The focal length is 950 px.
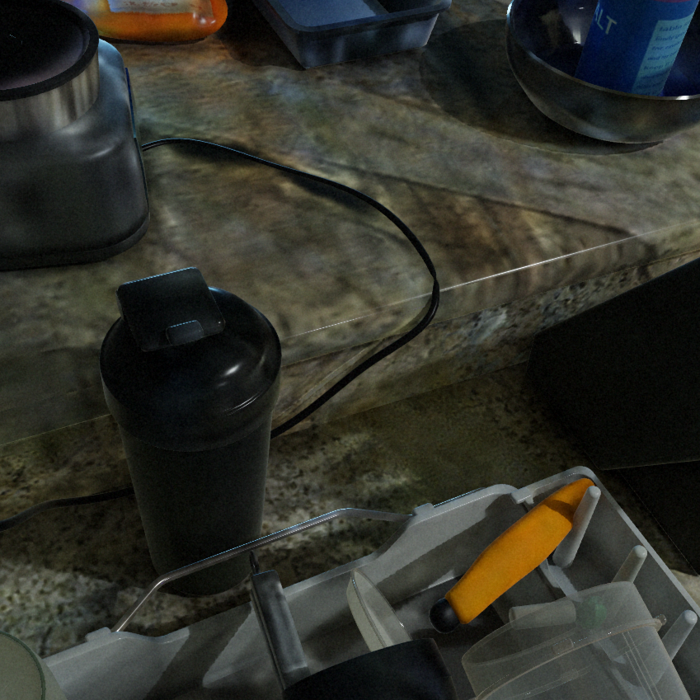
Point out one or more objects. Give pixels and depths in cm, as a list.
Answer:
- orange handled utensil (511, 550): 50.8 cm
- clear cup (538, 674): 43.8 cm

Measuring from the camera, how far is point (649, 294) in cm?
57.4

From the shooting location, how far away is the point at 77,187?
573 millimetres

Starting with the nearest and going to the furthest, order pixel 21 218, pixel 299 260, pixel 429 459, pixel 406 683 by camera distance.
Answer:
pixel 406 683 < pixel 21 218 < pixel 299 260 < pixel 429 459

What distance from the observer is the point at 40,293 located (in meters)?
0.593

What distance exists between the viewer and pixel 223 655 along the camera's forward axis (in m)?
0.524

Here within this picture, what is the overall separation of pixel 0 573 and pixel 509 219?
0.414 m

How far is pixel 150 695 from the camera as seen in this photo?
0.515 m

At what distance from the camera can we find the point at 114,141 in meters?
0.574

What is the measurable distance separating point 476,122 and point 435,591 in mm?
376

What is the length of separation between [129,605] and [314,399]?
0.185 m

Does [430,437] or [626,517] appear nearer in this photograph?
[626,517]

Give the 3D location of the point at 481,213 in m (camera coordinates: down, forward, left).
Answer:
(-0.096, 0.680, -0.093)

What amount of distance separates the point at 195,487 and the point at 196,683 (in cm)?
12.1

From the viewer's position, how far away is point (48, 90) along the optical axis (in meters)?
0.548

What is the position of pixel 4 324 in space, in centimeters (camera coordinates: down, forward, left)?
(-1.6, 57.3, 20.9)

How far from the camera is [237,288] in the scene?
61.0cm
